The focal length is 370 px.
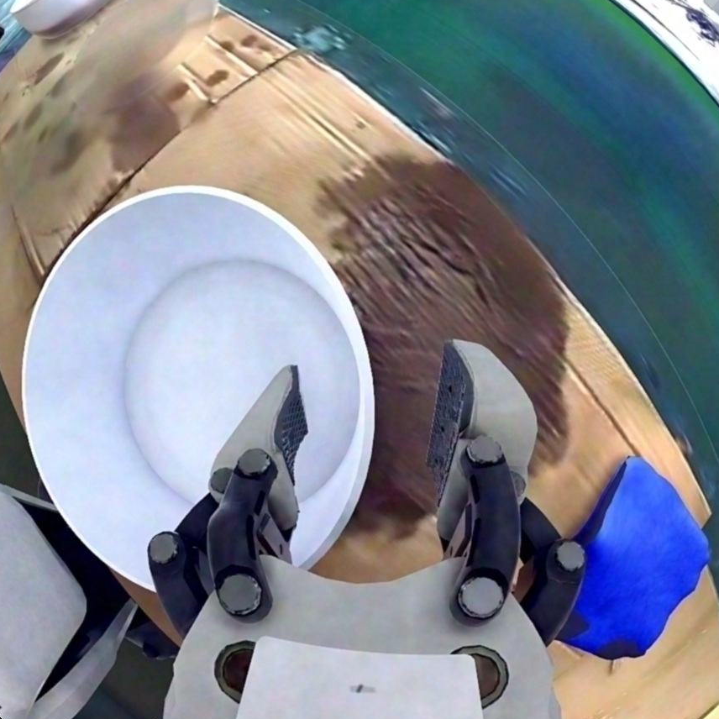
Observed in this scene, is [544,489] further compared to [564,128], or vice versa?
[564,128]

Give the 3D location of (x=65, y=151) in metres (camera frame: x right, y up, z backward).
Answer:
(-0.265, 0.178, -0.212)

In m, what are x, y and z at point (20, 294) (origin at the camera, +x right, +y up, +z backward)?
(-0.293, 0.050, -0.216)

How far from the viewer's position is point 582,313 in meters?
0.19

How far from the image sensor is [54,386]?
5.36 inches

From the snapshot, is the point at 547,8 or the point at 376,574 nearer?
the point at 376,574

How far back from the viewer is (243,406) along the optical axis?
0.636 feet

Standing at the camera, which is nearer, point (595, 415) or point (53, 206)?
point (595, 415)

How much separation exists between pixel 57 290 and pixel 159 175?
0.12 meters

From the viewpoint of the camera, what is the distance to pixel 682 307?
202mm

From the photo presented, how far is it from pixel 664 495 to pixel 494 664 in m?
0.23

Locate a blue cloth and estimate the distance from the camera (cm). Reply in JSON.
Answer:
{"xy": [647, 548], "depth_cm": 16.8}

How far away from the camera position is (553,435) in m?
0.19

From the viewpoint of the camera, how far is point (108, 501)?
14.4 centimetres

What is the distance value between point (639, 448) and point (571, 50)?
352 millimetres

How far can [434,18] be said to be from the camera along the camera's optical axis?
0.22 metres

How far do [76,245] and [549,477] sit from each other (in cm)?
26.9

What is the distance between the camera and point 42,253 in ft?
0.70
